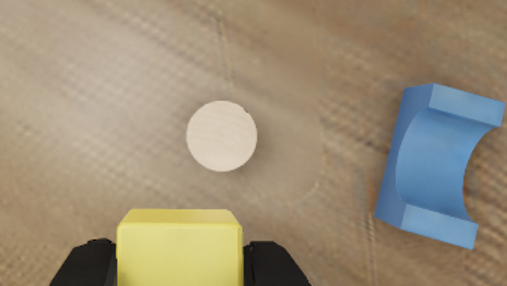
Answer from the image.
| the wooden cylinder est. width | 0.028 m |
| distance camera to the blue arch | 0.227 m |
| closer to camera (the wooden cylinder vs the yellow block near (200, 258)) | the yellow block |
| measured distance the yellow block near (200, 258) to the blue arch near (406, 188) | 0.134 m |
